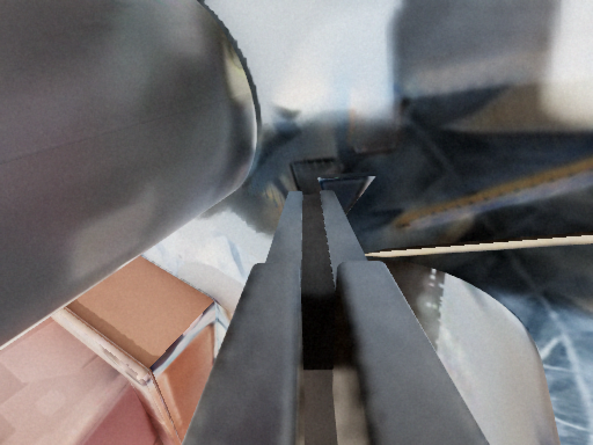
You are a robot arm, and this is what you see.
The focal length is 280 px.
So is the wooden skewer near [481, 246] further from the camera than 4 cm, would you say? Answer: Yes.
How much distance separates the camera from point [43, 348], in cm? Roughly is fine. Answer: 15
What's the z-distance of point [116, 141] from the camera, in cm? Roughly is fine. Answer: 5
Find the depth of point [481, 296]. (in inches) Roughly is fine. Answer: 3
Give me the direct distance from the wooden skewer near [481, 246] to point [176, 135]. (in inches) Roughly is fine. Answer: 3
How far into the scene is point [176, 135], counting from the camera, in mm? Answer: 66
